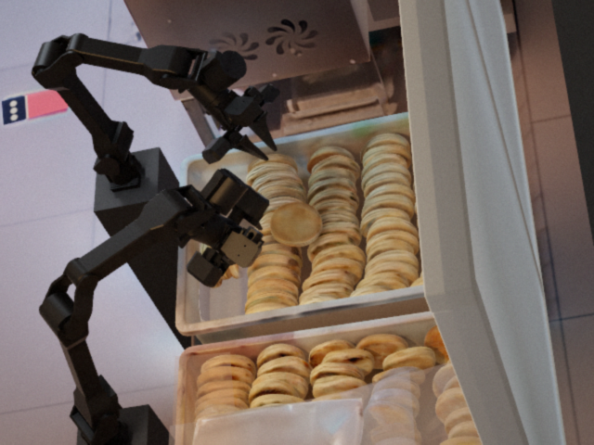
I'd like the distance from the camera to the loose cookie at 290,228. approx. 277 cm
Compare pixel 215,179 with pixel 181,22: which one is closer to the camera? pixel 215,179
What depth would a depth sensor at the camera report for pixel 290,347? approx. 264 cm
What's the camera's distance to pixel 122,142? approx. 298 cm
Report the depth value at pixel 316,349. approx. 263 cm
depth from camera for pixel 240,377 approx. 266 cm
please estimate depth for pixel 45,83 approx. 281 cm
